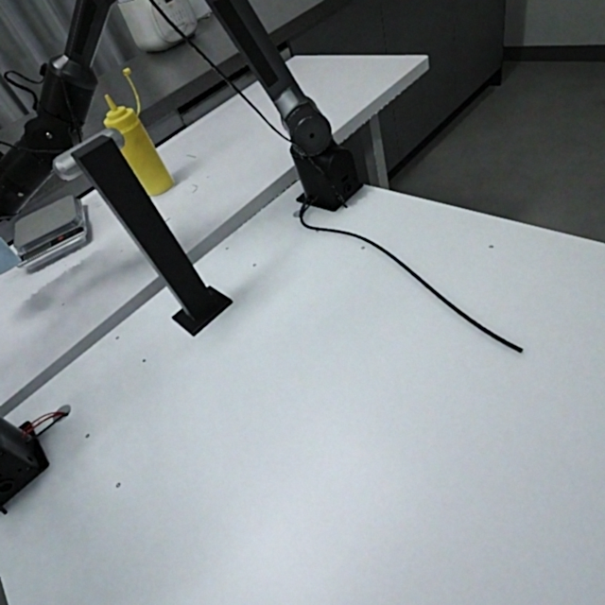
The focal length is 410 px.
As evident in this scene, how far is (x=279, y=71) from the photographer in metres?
0.558

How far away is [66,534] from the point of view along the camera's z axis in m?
0.421

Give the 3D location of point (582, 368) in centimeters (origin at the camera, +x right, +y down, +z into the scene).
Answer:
(26.3, 6.2, 38.7)

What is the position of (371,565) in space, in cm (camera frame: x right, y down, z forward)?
(5.5, 21.0, 32.9)

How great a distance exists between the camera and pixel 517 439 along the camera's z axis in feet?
1.187

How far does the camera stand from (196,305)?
0.566 m

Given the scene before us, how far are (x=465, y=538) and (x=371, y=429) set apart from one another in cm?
11.7

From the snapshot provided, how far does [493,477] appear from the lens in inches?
13.64

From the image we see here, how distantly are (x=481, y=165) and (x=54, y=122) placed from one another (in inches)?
71.55

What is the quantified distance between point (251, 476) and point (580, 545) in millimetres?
274

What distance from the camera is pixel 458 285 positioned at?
1.630ft

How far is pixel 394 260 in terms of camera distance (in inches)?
21.68

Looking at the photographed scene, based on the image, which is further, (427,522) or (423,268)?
(423,268)

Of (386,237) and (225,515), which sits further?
(386,237)

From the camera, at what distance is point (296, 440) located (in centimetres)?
41.9

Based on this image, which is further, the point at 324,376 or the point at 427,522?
the point at 324,376

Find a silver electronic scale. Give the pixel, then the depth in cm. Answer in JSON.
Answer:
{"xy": [57, 222], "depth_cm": 85.2}

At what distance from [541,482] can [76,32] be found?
67.3cm
